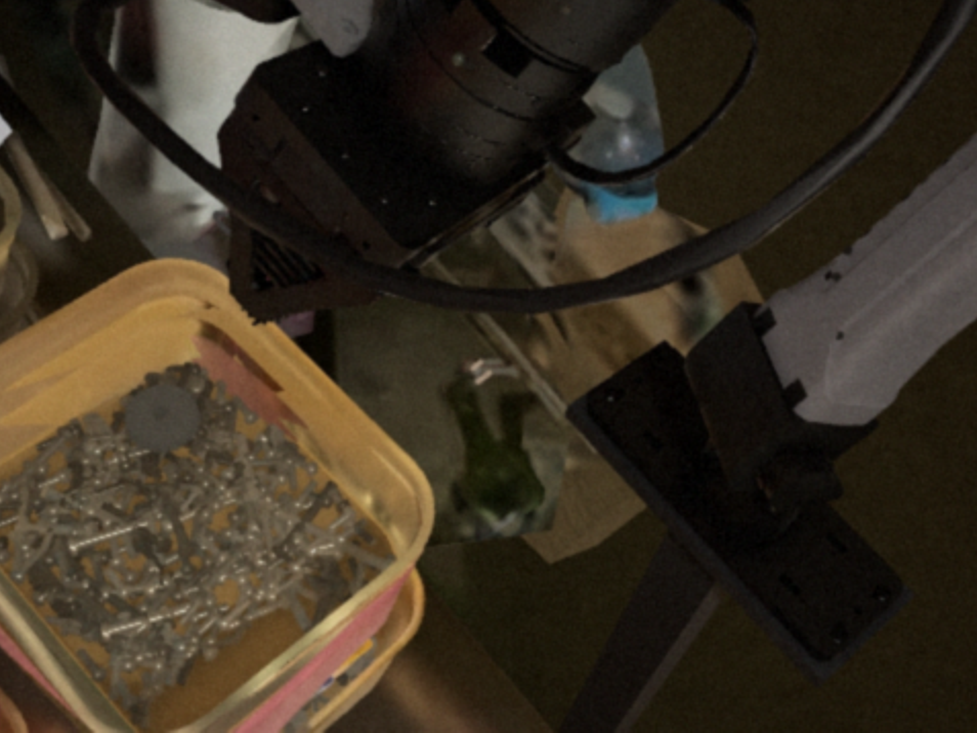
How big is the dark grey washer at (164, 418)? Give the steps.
True size: about 3.2 cm
Edges: (124, 418), (200, 418)
Apparent size = 200 - 124 = 76 px
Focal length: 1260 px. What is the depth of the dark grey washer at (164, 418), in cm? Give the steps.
Distance = focal length * true size / apparent size = 1260 * 3.2 / 76 = 53.1 cm
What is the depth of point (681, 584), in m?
0.783
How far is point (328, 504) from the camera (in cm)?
55.4
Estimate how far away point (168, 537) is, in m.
0.536
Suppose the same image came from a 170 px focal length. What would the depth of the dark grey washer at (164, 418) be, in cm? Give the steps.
Distance = focal length * true size / apparent size = 170 * 3.2 / 76 = 7.2 cm
